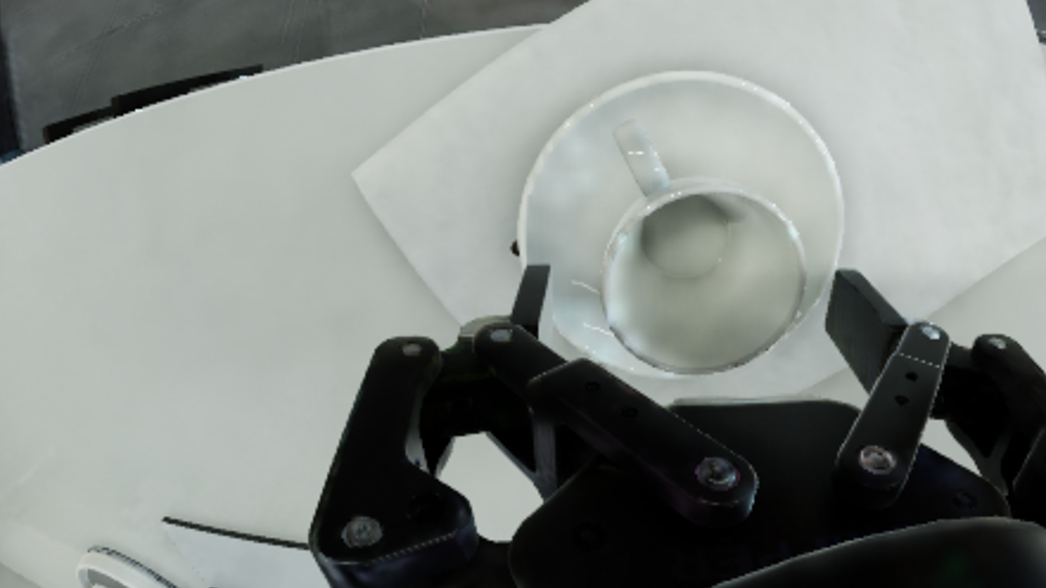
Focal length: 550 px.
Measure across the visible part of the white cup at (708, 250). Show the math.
Physical size ≈ 5.9 cm
Edge pixels: (609, 242), (806, 259)
Apparent size = sqrt((806 - 609)^2 + (259 - 242)^2) = 198 px
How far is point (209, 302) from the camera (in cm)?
22.3
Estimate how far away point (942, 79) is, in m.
0.182
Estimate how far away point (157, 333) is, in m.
0.231
